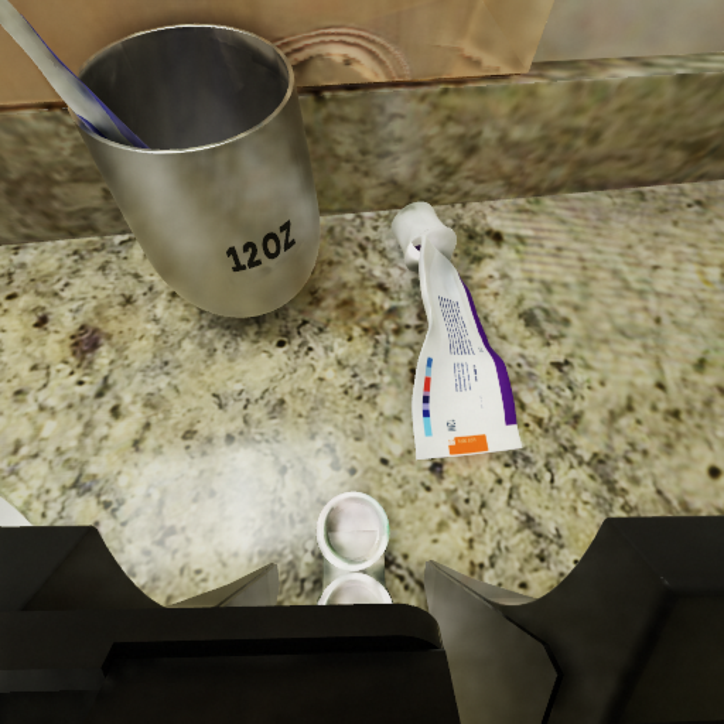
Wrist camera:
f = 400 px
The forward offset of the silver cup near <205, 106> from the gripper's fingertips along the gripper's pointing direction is 11.6 centimetres.
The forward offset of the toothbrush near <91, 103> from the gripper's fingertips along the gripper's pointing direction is 4.2 centimetres.
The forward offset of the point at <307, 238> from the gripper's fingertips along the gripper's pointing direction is 9.0 centimetres.
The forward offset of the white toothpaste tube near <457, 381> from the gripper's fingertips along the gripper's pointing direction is 7.9 centimetres.
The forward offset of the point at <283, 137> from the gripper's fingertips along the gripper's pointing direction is 5.9 centimetres.
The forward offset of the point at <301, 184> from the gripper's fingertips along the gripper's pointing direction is 7.6 centimetres.
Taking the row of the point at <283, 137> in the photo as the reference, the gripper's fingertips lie below it.
